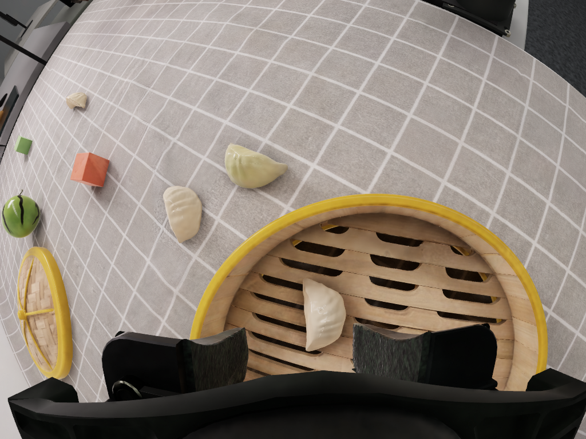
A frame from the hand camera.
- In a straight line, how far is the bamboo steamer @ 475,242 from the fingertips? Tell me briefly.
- My estimate: 11.5 centimeters.
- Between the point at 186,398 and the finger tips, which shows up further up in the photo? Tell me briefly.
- The finger tips are further up in the photo.
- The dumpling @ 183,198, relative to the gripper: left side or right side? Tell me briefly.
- Left!
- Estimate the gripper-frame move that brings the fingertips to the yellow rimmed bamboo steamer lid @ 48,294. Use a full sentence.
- The gripper should go 35.0 centimeters left, 3.0 centimeters down and 14.9 centimeters forward.
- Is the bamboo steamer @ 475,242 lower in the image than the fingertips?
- No.
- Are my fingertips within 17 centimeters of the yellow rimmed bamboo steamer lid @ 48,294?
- No
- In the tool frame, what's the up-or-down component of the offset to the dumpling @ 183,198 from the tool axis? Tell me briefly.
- You need 9.0 centimeters up.
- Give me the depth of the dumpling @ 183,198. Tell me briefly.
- The depth is 22.0 centimeters.
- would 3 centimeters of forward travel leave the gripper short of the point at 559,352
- No
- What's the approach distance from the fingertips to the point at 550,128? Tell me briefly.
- Roughly 2.6 centimeters ahead of the tips.
